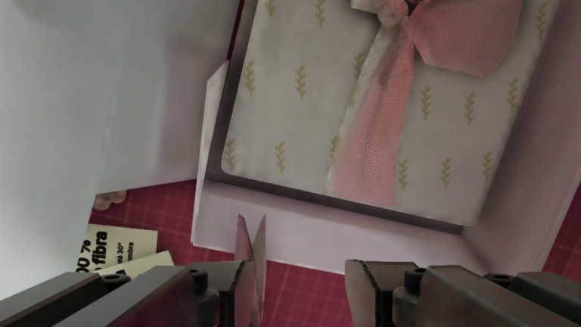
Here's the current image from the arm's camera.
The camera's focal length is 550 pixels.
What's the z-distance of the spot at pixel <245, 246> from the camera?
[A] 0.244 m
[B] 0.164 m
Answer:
[A] 0.244 m
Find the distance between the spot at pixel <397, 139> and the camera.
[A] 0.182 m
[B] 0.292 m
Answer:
[B] 0.292 m
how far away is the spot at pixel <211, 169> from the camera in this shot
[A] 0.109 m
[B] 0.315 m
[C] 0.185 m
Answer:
[B] 0.315 m
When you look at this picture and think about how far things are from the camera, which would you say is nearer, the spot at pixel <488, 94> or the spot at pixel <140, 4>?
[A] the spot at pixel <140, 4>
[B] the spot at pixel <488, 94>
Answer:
[A] the spot at pixel <140, 4>
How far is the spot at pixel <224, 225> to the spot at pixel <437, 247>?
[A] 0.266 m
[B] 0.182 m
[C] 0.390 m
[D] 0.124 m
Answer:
[D] 0.124 m
